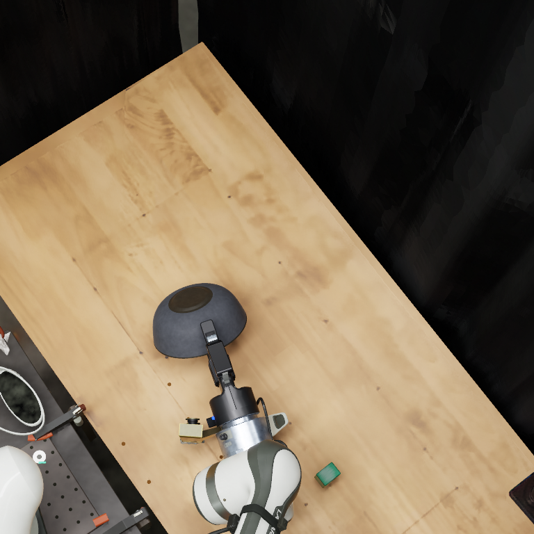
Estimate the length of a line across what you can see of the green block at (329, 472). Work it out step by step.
Real size ≈ 4.2 cm
Edge pixels: (318, 482), (336, 467)
Size in the image = √((336 − 318)² + (482 − 467)²) = 23 px
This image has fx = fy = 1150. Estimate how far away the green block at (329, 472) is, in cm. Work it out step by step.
Depth = focal length × real size / size in the image = 1150 × 4.2 / 23 = 210.0 cm
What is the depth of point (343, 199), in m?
2.234
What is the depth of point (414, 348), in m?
2.091
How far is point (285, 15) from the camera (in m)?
1.996
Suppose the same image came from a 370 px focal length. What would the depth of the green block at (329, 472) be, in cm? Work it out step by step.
Depth = focal length × real size / size in the image = 370 × 4.2 / 23 = 67.6 cm
